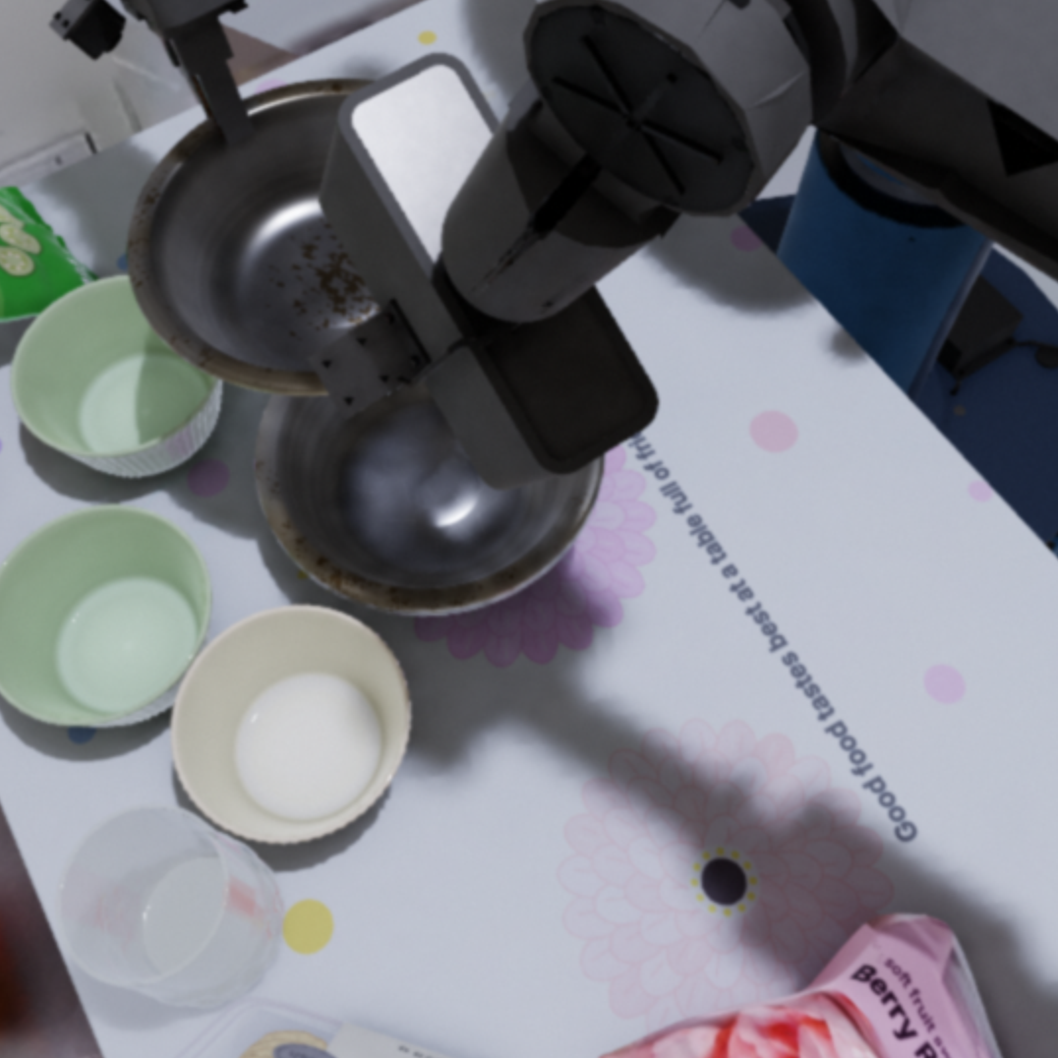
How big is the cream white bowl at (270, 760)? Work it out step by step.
True size ≈ 11.5 cm
Opposite edges: (171, 724), (410, 724)
Apparent size = 410 - 171 = 239 px
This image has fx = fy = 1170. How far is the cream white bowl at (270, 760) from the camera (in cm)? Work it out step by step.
Depth = focal length · true size / apparent size = 1170 · 11.5 / 239 = 56.3 cm
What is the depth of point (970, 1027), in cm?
50.2
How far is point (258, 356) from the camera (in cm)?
57.4
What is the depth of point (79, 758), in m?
0.612
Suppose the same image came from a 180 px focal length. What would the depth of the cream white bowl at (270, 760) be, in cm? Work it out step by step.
Depth = focal length · true size / apparent size = 180 · 11.5 / 239 = 8.7 cm
